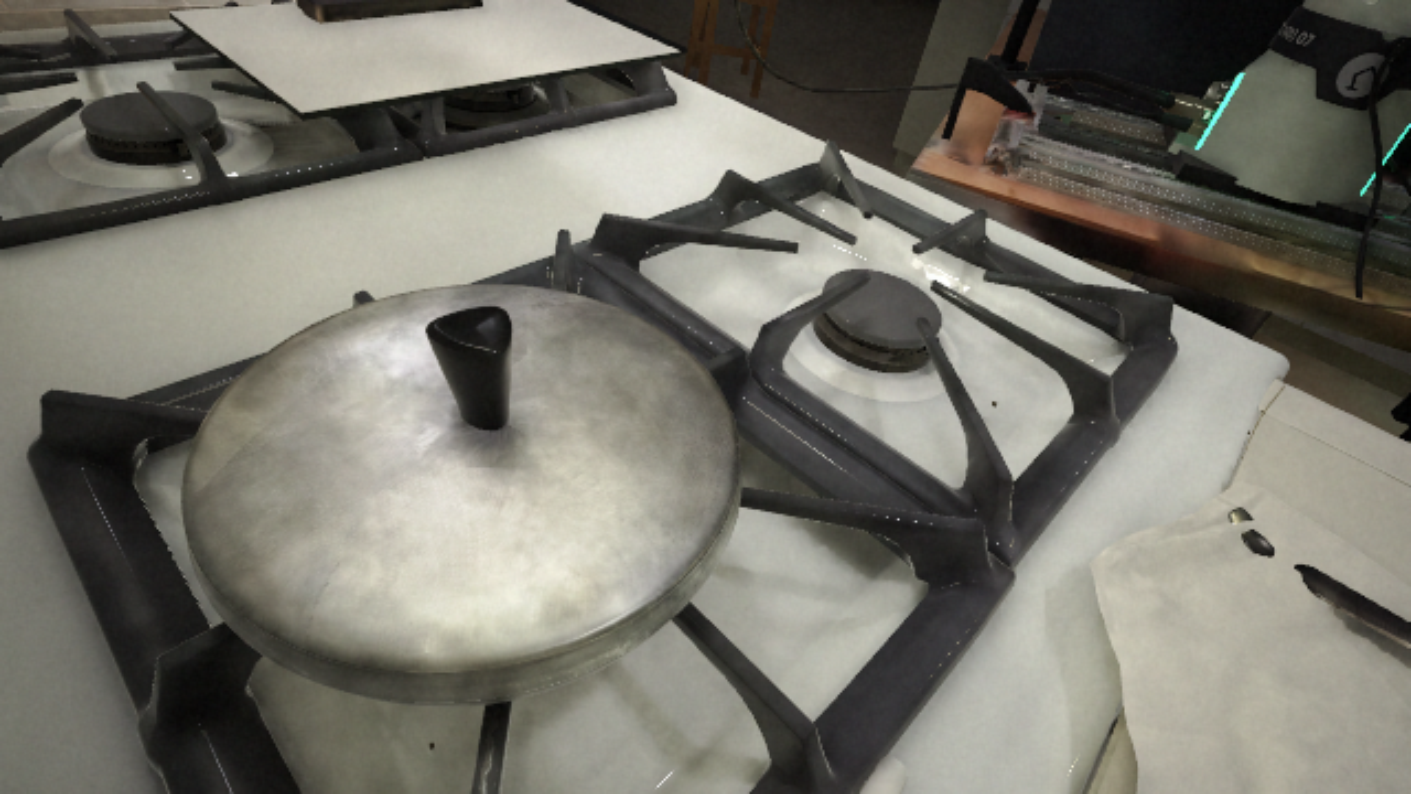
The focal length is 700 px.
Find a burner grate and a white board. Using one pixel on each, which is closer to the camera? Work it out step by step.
Burner grate: at (1132, 316), depth ≈ 37.6 cm
White board: at (378, 36), depth ≈ 49.5 cm
Comparison: 37.6 < 49.5
Closer: burner grate
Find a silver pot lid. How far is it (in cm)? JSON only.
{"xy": [578, 492], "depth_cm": 18.8}
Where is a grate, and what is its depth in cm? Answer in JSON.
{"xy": [382, 151], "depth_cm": 42.2}
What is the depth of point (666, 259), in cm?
40.4
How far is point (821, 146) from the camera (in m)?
0.539
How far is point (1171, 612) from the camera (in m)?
0.237
